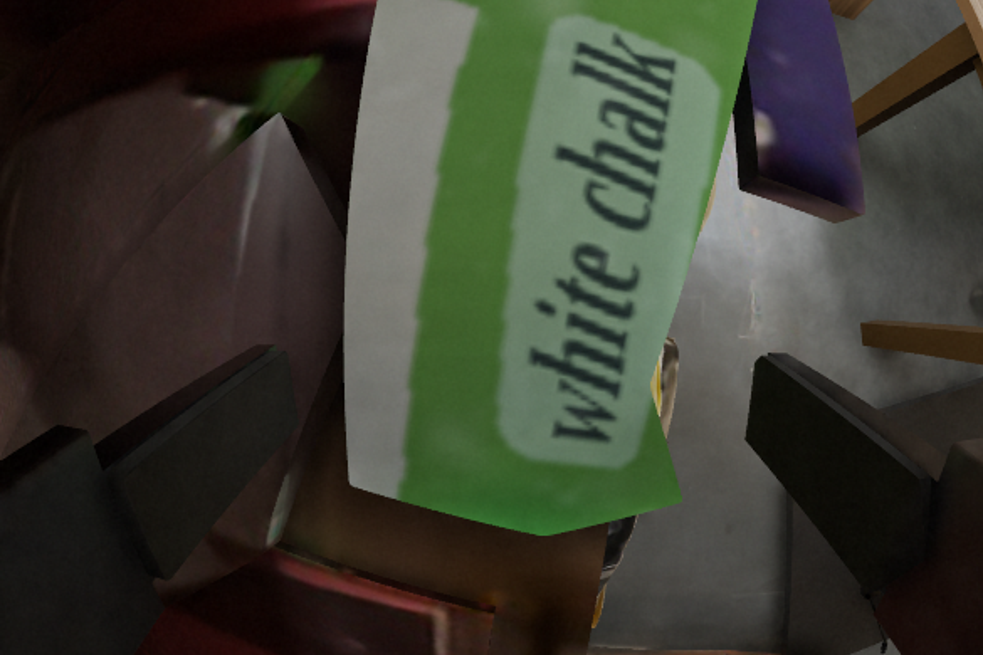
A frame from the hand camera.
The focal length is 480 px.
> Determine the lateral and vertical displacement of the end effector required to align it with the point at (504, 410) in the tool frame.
0.3 cm left and 0.6 cm down
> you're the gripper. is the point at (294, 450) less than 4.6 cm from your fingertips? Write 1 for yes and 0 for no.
0
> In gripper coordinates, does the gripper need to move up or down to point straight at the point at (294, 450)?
Down
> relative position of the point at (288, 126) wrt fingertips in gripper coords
5.6 cm left, 5.2 cm up and 3.7 cm forward
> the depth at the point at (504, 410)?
Roughly 8.6 cm
